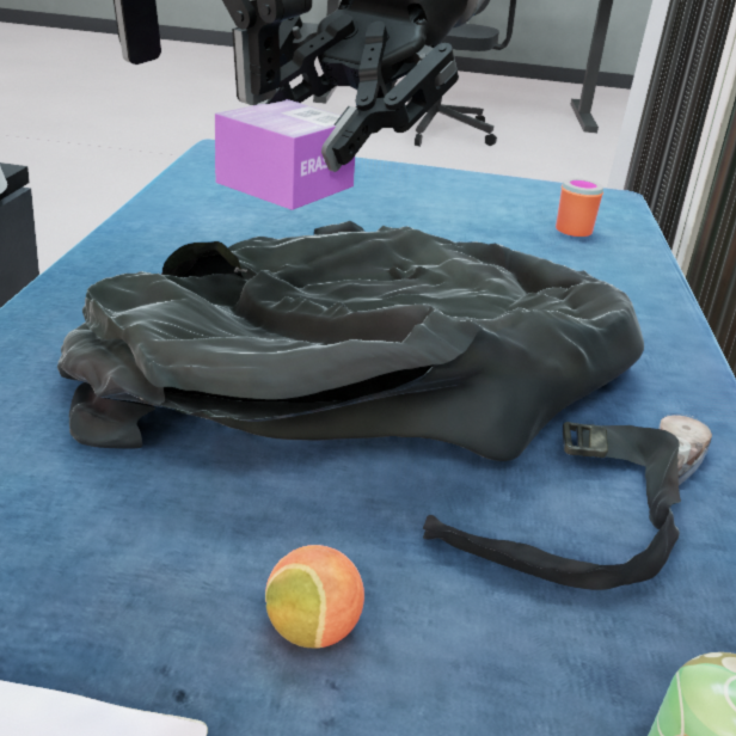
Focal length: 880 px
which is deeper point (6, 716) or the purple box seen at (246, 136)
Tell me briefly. The purple box seen at (246, 136) is the farther one.
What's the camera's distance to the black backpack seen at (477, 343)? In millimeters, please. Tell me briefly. It's about 517 millimetres away.
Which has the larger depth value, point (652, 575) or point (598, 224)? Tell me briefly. That would be point (598, 224).
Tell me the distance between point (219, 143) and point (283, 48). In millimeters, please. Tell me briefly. They're about 101 millimetres apart.
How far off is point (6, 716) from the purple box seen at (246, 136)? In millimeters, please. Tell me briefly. Looks like 332 millimetres.
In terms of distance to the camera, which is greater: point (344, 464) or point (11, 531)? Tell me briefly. The more distant is point (344, 464).
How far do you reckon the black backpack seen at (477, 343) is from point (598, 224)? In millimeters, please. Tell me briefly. Best guess: 546 millimetres.
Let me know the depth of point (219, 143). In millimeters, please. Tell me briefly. Around 538 millimetres.
